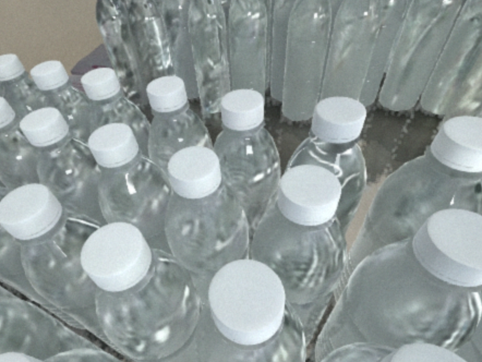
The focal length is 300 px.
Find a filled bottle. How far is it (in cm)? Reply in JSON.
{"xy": [245, 309], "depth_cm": 10.5}
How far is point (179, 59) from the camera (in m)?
0.531
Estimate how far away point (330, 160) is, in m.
0.184
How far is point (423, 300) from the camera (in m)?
0.128
